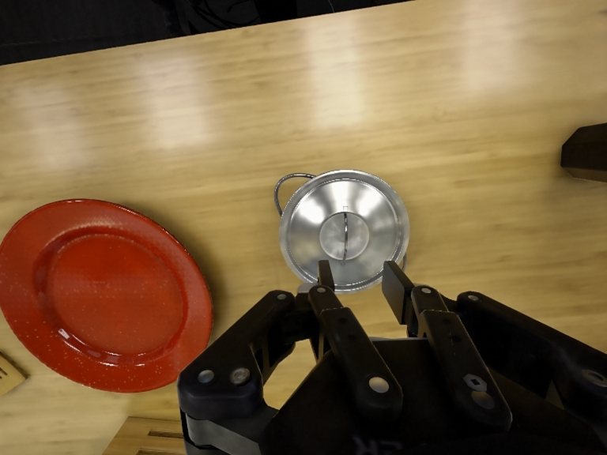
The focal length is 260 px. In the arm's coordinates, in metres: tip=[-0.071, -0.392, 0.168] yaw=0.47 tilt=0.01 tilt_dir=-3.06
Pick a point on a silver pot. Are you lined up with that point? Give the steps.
Silver pot: pixel (311, 176)
Where the gripper would land: (340, 236)
Error right in the image ≈ -0.028 m
Error up in the image ≈ 0.055 m
Image right, in the arm's axes = (cos(yaw), sin(yaw)) = (cos(0.47), sin(0.47)) = (0.892, 0.453)
Image up, in the arm's axes = (-sin(yaw), cos(yaw)) = (-0.453, 0.892)
Move = error right * image right + error up * image up = -0.028 * (0.892, 0.453) + 0.055 * (-0.453, 0.892) = (-0.050, 0.036) m
Goal = tip + move = (-0.071, -0.392) + (-0.050, 0.036) = (-0.121, -0.356) m
Distance to move = sqrt((-0.050)^2 + 0.036^2) = 0.062 m
Lined up (within 0.02 m)? 0.062 >= 0.02, so no
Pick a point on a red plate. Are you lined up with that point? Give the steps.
Red plate: pixel (84, 318)
Where the gripper would land: (340, 236)
Error right in the image ≈ -0.317 m
Error up in the image ≈ -0.129 m
Image right, in the arm's axes = (cos(yaw), sin(yaw)) = (cos(0.47), sin(0.47)) = (0.892, 0.453)
Image up, in the arm's axes = (-sin(yaw), cos(yaw)) = (-0.453, 0.892)
Move = error right * image right + error up * image up = -0.317 * (0.892, 0.453) + (-0.129) * (-0.453, 0.892) = (-0.224, -0.259) m
Goal = tip + move = (-0.071, -0.392) + (-0.224, -0.259) = (-0.295, -0.651) m
Distance to move = sqrt((-0.224)^2 + (-0.259)^2) = 0.342 m
Lined up (within 0.02 m)? 0.342 >= 0.02, so no
